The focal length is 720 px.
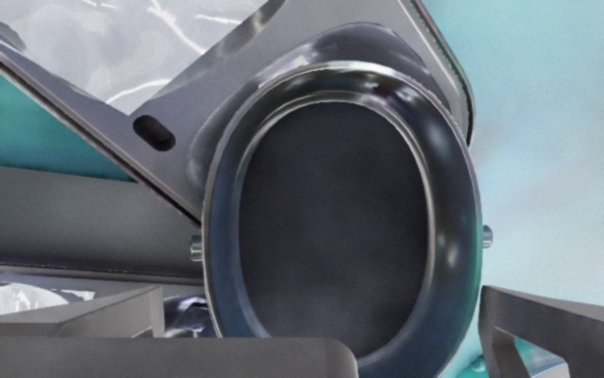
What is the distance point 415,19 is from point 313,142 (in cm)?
4.6

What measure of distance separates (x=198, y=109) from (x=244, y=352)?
0.08m

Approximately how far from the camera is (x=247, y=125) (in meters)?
0.20

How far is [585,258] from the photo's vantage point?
342 mm

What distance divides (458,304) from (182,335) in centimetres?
11.5

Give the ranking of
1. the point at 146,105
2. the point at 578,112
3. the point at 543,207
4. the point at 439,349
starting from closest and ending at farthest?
the point at 146,105 → the point at 439,349 → the point at 578,112 → the point at 543,207

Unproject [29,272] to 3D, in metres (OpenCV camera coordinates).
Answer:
(-0.076, 0.023, 0.201)

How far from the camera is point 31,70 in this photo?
0.536 ft

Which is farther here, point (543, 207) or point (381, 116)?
point (543, 207)

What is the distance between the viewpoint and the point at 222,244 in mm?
203

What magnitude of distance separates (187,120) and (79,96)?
2.7 cm

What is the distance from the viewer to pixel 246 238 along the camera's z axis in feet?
0.69

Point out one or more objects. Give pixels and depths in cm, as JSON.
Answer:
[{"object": "black oval shell", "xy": [369, 206], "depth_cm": 21.2}]

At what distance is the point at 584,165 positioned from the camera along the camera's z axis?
0.985 ft

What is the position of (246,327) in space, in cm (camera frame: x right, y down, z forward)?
(-1.6, 4.0, 20.8)

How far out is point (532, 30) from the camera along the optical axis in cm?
24.8

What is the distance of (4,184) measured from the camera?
21.6 centimetres

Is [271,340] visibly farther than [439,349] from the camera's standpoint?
No
